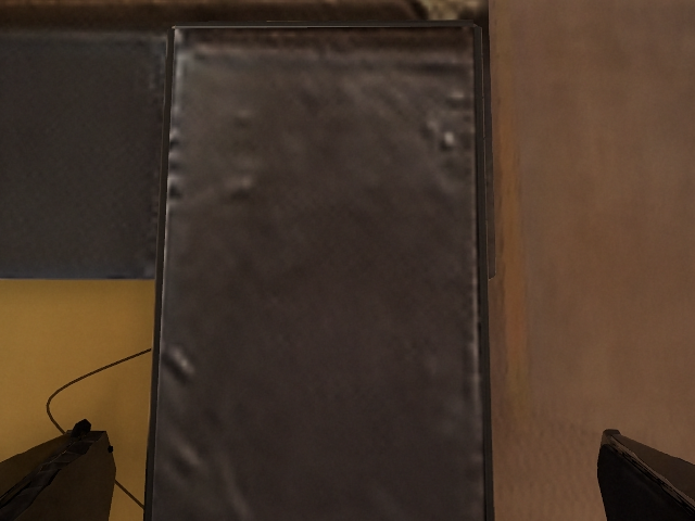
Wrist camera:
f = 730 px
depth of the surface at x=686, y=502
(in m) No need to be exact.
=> about 0.07 m
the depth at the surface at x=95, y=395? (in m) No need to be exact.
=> about 0.09 m
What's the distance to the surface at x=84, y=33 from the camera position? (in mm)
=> about 92 mm
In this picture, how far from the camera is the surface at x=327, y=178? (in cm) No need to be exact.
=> about 8 cm
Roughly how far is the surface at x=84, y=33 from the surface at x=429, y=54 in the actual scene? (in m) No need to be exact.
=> about 0.04 m
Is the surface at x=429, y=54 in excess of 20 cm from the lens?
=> no
